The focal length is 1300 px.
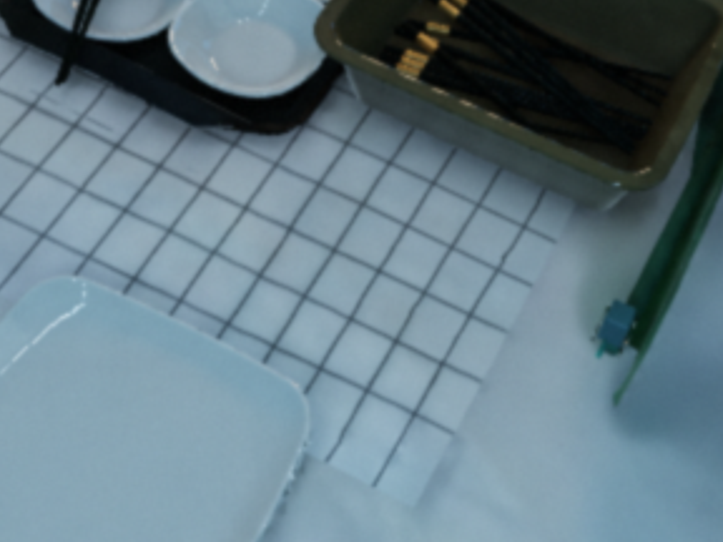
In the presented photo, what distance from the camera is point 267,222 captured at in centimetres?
104.1

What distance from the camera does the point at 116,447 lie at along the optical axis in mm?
920

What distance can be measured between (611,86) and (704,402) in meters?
0.303

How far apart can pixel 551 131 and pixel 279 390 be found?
13.24 inches

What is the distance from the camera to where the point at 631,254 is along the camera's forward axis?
1044 millimetres

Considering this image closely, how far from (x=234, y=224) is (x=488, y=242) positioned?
0.661 feet

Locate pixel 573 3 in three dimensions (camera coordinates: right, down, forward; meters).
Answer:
(0.188, -0.238, 1.130)

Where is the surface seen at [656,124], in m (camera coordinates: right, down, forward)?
(0.250, -0.124, 1.078)

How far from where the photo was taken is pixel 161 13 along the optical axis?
3.695 feet

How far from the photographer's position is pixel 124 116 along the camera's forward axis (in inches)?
42.72

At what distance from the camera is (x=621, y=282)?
1030 millimetres

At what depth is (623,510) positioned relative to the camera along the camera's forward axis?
93.6cm

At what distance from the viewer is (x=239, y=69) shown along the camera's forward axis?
110.6 cm

